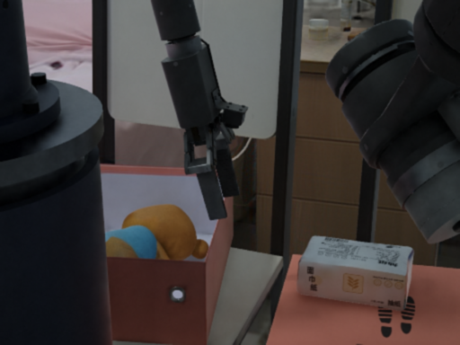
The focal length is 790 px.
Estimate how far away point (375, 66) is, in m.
0.539
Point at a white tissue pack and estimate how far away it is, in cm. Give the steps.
Pixel: (339, 266)
Edges: (298, 266), (410, 279)
Apparent size = sqrt((410 - 298)^2 + (279 - 266)^2) = 113 px
Real size ≈ 13.9 cm
Distance = focal length * real size / apparent size = 790 * 13.9 / 113 = 97.2 cm
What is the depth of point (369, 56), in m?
0.539
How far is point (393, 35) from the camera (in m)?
0.538
